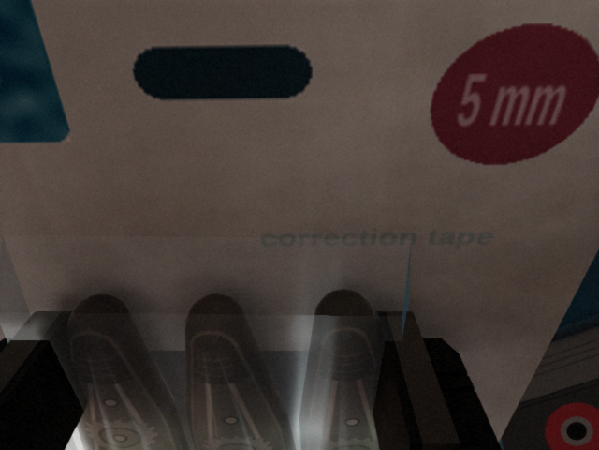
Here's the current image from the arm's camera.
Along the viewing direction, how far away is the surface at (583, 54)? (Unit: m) Around 0.077 meters.
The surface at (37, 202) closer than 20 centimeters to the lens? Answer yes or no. yes
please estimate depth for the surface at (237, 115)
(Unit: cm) 8.4 centimeters, roughly.
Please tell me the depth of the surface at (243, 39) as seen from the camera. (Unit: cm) Somewhere near 7.6 centimeters.
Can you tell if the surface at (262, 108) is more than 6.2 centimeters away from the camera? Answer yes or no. yes
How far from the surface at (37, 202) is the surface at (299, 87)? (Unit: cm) That's roughly 4.9 centimeters.
